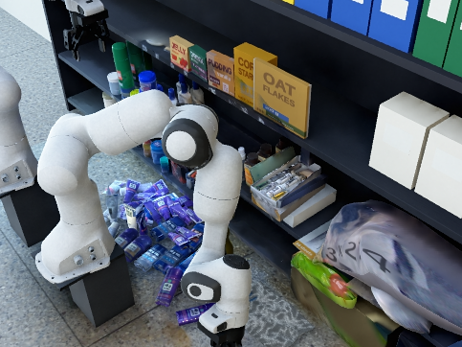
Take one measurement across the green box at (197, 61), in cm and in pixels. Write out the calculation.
Real size ≈ 8.9 cm
Edge pixels: (197, 45), (198, 76)
Size in the image = √((198 − 197)² + (76 − 45)²) = 31 px
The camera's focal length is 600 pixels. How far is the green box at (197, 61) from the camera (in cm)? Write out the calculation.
Depth = focal length × real size / size in the image = 600 × 8.9 / 31 = 172.3 cm
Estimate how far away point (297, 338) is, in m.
1.76
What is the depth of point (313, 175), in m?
1.77
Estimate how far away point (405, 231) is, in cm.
155.3
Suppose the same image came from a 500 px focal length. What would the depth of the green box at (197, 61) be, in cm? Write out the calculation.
Depth = focal length × real size / size in the image = 500 × 8.9 / 31 = 143.5 cm
